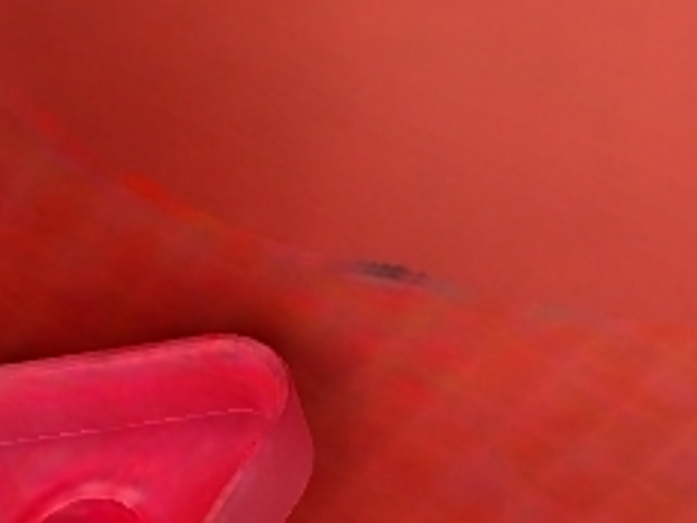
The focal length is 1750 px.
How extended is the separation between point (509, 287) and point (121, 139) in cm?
4.2

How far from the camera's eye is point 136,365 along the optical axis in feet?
0.596

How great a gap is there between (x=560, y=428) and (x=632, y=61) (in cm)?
4.4

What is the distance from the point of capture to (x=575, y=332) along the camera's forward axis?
0.601 feet

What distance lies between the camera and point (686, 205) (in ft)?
0.573

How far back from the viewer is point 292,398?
0.173m

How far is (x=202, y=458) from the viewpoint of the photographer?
0.601 ft

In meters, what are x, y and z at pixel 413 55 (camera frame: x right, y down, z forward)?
(0.006, -0.019, 0.166)

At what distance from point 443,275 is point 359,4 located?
31mm

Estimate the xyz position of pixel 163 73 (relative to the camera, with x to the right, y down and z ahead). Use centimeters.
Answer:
(-1.7, -1.8, 16.7)

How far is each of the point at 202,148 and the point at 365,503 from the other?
0.160ft

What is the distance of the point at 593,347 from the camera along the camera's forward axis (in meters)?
0.184

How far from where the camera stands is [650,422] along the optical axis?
0.190 metres

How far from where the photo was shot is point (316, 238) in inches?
6.97

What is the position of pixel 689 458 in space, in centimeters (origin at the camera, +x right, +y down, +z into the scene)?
(3.8, 2.2, 19.3)

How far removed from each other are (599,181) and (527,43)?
1.7 centimetres

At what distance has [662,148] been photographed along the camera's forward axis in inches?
6.73

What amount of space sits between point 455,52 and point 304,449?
0.141 ft

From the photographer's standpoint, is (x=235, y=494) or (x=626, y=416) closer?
(x=235, y=494)
